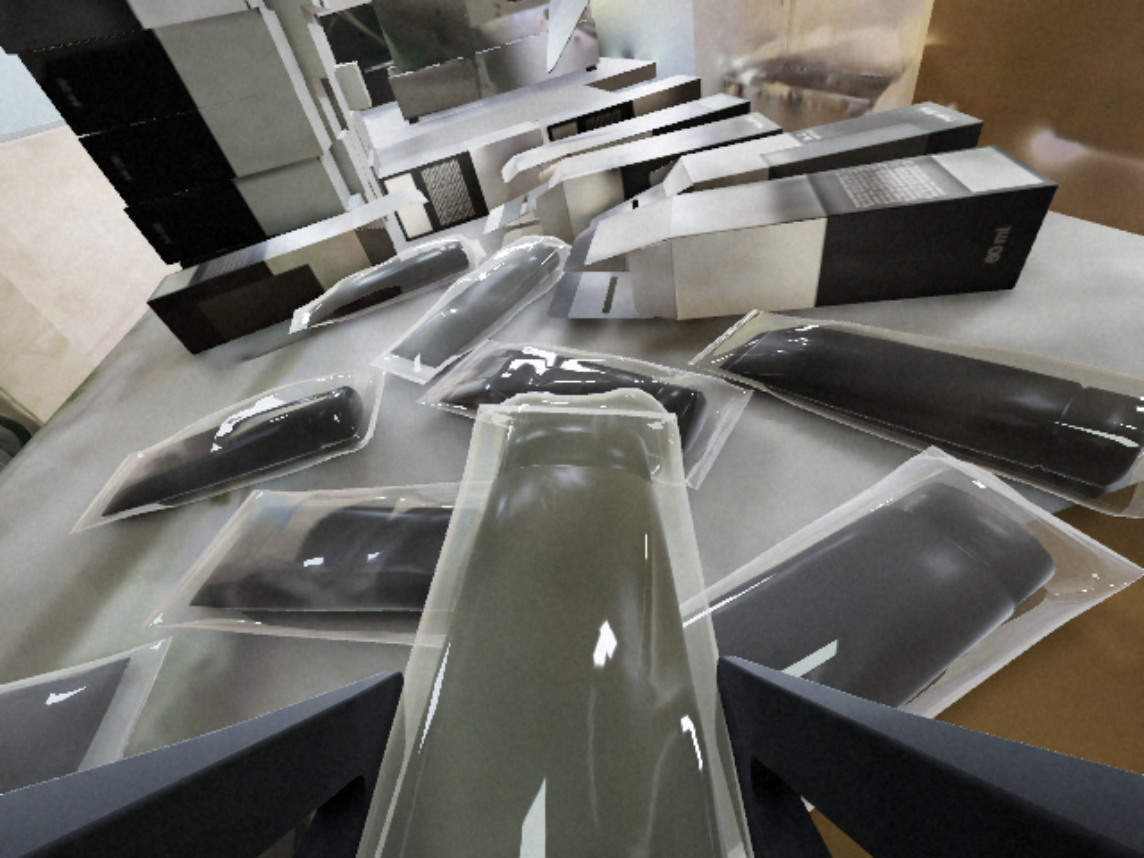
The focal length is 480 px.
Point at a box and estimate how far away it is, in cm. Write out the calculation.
Position in the image: (353, 243)
Endpoints: (162, 321), (391, 236)
Size in pixels = sqrt((391 - 162)^2 + (321 - 236)^2) = 244 px
Physical size: about 19.0 cm
Distance from the camera = focal length * physical size / size in pixels = 480 * 19.0 / 244 = 37.4 cm
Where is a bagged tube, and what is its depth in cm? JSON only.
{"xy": [935, 381], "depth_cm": 17.4}
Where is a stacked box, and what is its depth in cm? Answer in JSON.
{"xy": [142, 172], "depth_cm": 39.0}
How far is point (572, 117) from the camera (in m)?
0.48
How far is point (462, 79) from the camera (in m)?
1.17
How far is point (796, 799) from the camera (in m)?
0.06
